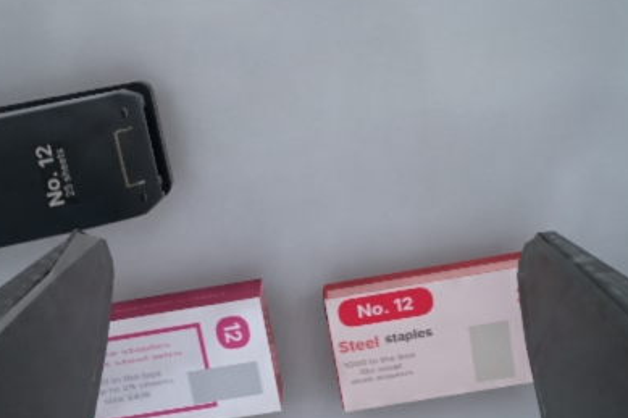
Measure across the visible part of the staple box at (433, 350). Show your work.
Real span ~ 3.8 cm
Endpoints: (421, 268), (441, 396)
Span in pixels = sqrt((441 - 421)**2 + (396 - 268)**2) = 130 px
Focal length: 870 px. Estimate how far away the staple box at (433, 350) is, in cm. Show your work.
Distance = focal length * real span / span in pixels = 870 * 3.8 / 130 = 25.4 cm
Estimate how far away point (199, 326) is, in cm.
24.5
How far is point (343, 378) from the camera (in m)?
0.252
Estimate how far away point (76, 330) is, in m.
0.129
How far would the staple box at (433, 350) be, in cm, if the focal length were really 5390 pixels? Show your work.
Distance = focal length * real span / span in pixels = 5390 * 3.8 / 130 = 157.6 cm
